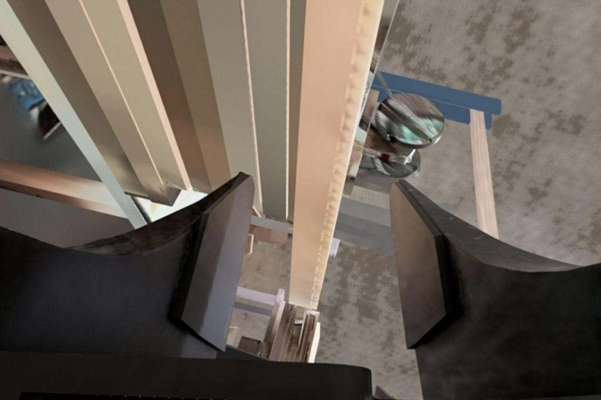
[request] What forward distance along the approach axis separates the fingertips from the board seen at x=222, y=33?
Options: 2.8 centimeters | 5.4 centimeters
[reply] 2.8 centimeters
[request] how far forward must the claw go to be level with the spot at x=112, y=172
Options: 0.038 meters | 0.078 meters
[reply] 0.038 meters
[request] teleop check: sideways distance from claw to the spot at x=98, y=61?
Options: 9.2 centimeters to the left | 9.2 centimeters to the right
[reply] 9.2 centimeters to the left
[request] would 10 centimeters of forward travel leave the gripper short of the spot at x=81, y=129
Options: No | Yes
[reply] No
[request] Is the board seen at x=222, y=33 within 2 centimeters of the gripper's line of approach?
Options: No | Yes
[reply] No
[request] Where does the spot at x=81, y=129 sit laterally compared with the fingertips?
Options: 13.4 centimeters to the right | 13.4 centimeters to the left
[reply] 13.4 centimeters to the left
